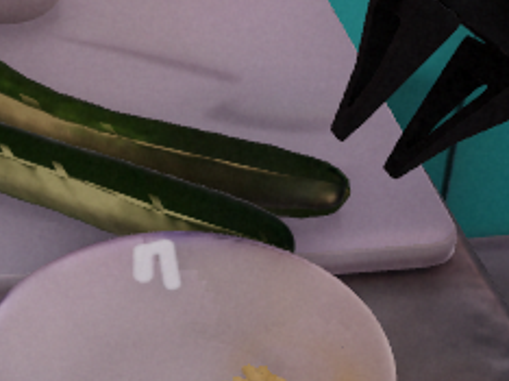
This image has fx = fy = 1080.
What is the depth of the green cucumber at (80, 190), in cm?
59.3
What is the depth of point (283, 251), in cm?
52.5
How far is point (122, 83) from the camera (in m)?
0.73
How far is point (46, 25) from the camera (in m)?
0.81
